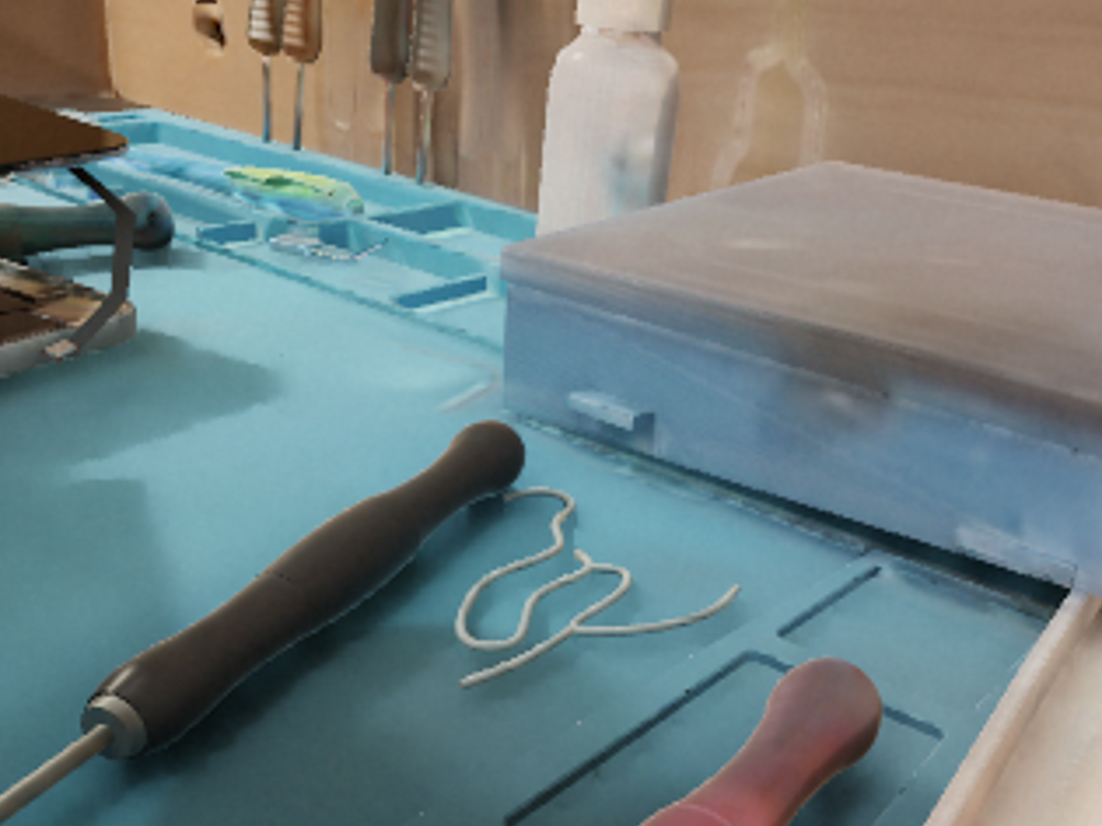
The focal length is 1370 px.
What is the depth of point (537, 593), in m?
0.224
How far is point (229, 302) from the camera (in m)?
0.357
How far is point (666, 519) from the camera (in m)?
0.260
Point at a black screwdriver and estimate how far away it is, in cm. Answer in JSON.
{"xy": [344, 561], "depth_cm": 20.9}
